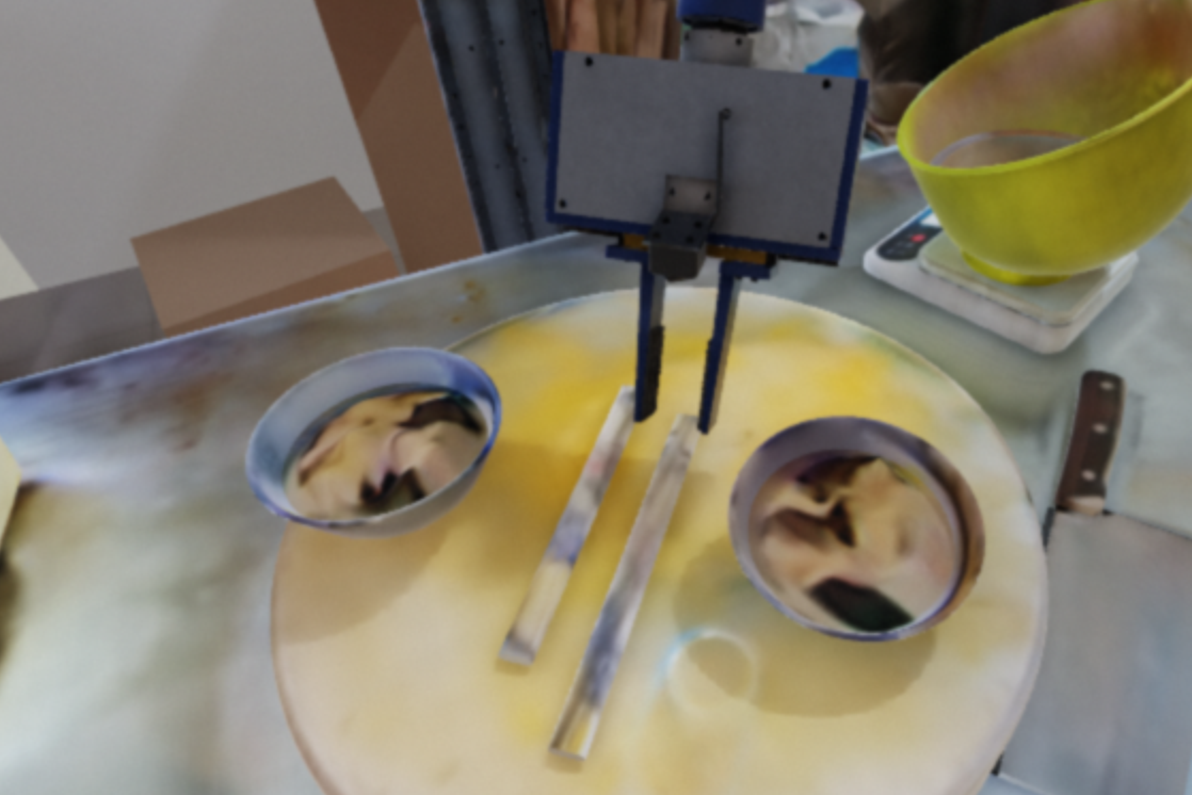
Input: Depth of the small bowl at <344, 474> from the viewer?
a. 0.426 m
b. 0.203 m
c. 0.894 m
d. 1.878 m
Output: a
Input: Could you tell me whether the small bowl at <344, 474> would fit into a gap 0.06 m wide?
a. Yes
b. No
Output: b
Input: Work out how far the steel cleaver at <1133, 657> is from the small bowl at <344, 474>.
a. 0.671 m
b. 0.434 m
Output: b
